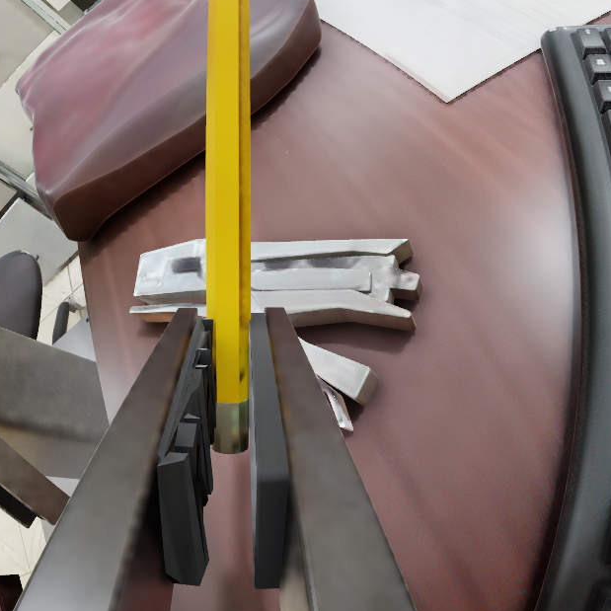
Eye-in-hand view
**What advance is still needed to bring the fingertips level with the white form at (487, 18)?
[A] 20.7 cm
[B] 40.9 cm
[C] 160.9 cm
[D] 81.2 cm**
[A]

**The gripper must shift which way to line up with the white form, left or right?
[A] left
[B] right**
[B]

**In the gripper frame, how far must I translate up or down so I'm aligned with the white form?
[A] up: 16.7 cm
[B] down: 16.7 cm**
[A]

